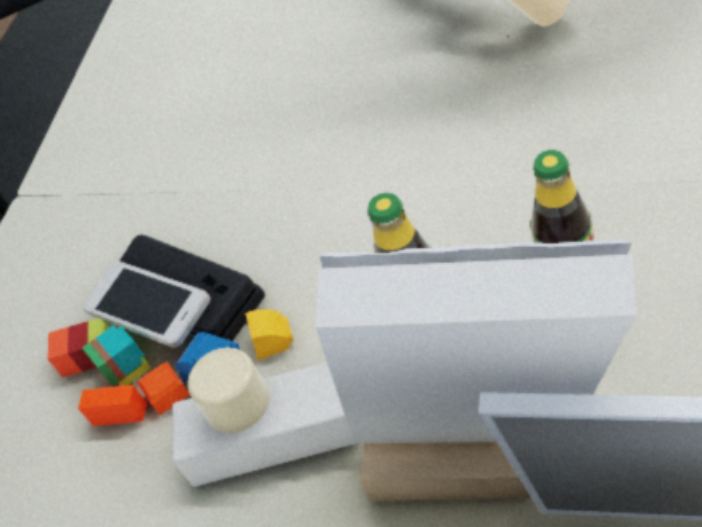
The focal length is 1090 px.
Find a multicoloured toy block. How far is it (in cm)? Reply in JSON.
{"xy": [118, 356], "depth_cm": 98.4}
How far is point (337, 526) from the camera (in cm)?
88.4
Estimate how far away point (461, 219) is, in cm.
107.8
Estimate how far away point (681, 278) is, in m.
0.989
